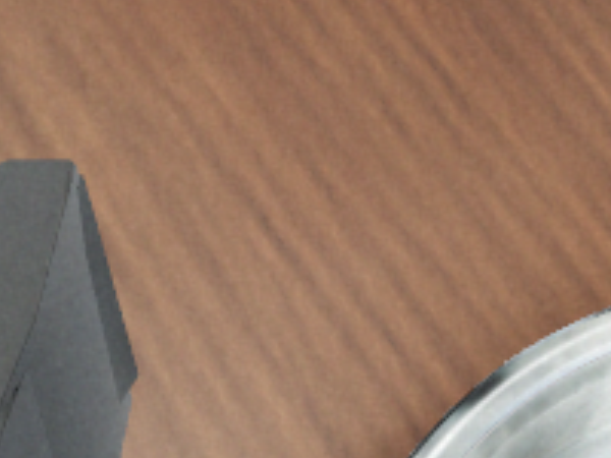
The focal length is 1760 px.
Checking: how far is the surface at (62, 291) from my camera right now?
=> Approx. 110 mm.
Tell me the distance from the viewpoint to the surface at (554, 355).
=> Approx. 186 mm.
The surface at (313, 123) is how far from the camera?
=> Approx. 235 mm.
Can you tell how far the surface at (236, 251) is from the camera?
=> Approx. 228 mm.
